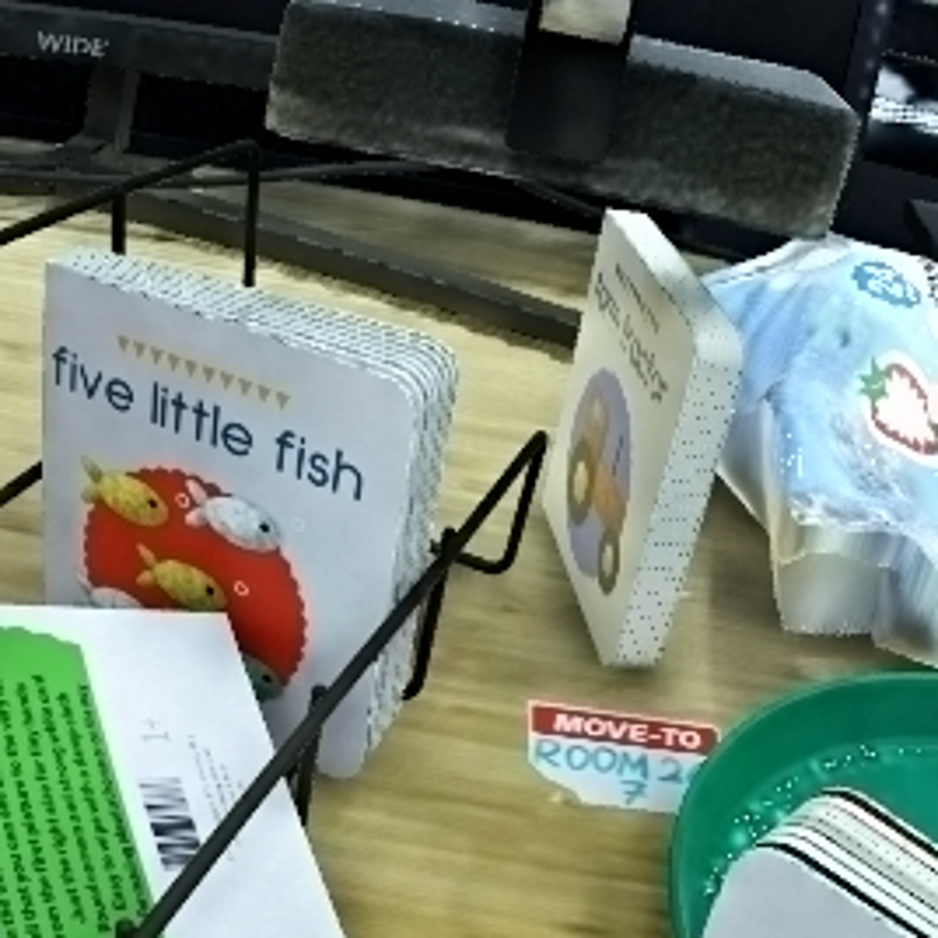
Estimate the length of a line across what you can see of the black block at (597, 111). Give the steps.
Physical span ≈ 12.3 cm
Edge pixels: (277, 48), (849, 162)
Span in the image = sqrt((849 - 277)^2 + (162 - 48)^2) = 583 px
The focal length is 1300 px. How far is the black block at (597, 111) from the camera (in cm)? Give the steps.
Distance = focal length * physical span / span in the image = 1300 * 12.3 / 583 = 27.4 cm
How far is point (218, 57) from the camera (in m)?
0.547
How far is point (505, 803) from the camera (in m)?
0.296
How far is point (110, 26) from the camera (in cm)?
54.3
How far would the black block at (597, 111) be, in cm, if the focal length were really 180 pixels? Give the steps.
Distance = focal length * physical span / span in the image = 180 * 12.3 / 583 = 3.8 cm
